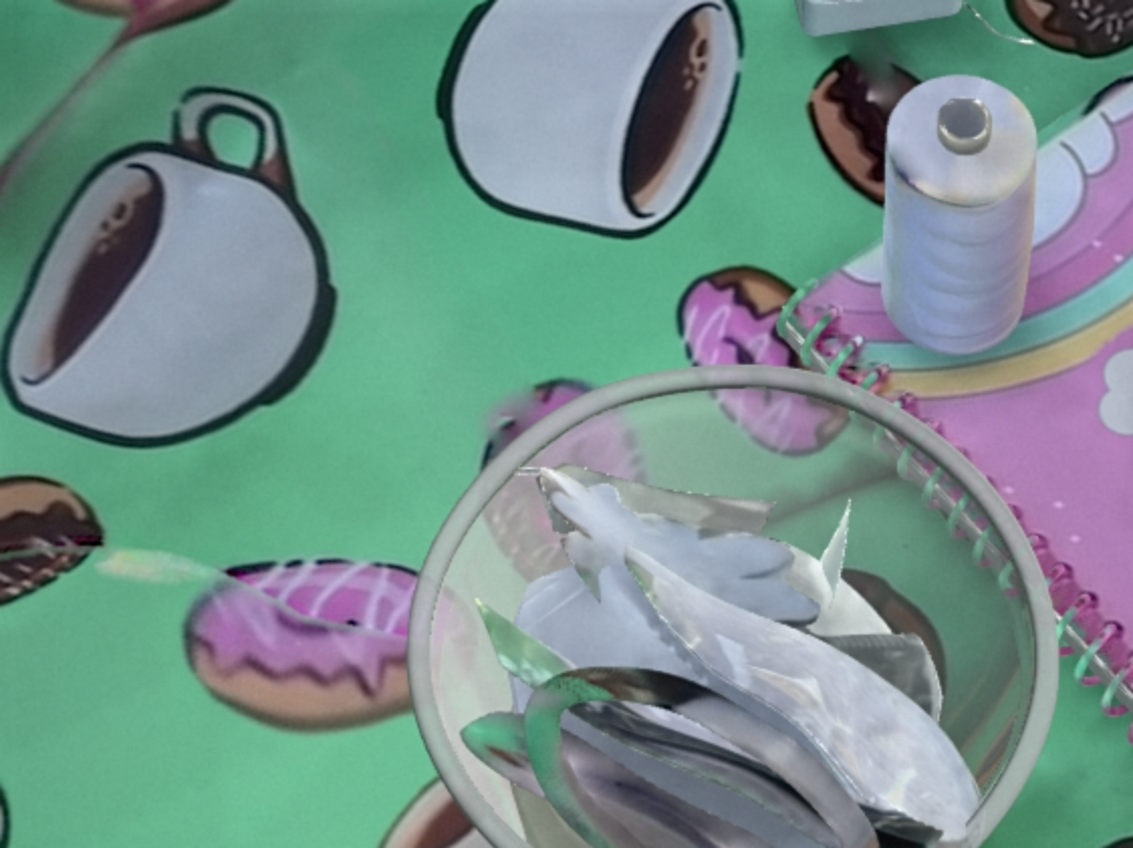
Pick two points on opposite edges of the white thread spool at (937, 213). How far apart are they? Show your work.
True size: about 2.9 cm
Endpoints: (885, 212), (1034, 217)
Size in pixels = sqrt((1034 - 885)^2 + (217 - 212)^2) = 149 px
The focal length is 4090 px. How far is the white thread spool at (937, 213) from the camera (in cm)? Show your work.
Distance from the camera = focal length * true size / size in pixels = 4090 * 2.9 / 149 = 79.6 cm
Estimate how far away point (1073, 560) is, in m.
0.816
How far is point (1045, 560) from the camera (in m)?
0.816
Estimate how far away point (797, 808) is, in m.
0.665
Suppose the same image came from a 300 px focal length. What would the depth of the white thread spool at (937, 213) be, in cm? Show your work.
Distance from the camera = focal length * true size / size in pixels = 300 * 2.9 / 149 = 5.8 cm
